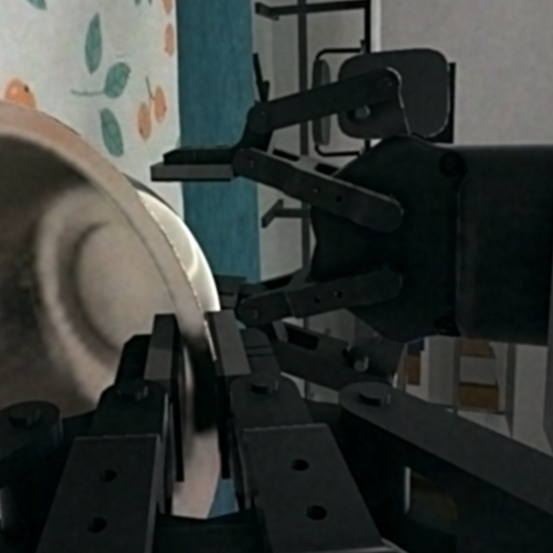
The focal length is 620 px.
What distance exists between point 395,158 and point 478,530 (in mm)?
164

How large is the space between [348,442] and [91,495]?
0.151 ft

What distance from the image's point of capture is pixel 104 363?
0.21 m

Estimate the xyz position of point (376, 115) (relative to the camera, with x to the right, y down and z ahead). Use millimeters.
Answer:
(38, -63, 241)

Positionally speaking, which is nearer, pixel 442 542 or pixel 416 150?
pixel 442 542

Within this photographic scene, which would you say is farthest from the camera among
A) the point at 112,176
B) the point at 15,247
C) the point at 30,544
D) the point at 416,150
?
the point at 416,150

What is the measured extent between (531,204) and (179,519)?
0.17 meters

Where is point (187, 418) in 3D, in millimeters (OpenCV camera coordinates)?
(-27, 40, 185)

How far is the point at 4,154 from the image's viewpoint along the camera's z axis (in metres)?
0.16

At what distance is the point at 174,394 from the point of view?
121 millimetres

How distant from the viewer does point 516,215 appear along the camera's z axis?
21.6cm

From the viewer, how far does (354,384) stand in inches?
4.61

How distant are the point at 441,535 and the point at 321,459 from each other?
36mm

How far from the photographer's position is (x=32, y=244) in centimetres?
20.5

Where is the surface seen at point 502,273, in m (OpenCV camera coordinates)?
(0.073, -0.003, 0.218)

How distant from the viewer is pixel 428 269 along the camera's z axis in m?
0.25

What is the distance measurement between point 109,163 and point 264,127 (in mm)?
127

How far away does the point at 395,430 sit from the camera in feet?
0.34

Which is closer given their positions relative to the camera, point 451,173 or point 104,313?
point 104,313

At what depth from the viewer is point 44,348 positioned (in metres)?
0.21

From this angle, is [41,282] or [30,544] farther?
[41,282]

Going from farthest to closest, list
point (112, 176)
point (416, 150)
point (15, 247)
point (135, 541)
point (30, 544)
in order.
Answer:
1. point (416, 150)
2. point (15, 247)
3. point (112, 176)
4. point (30, 544)
5. point (135, 541)

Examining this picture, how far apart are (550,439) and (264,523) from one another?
0.500ft
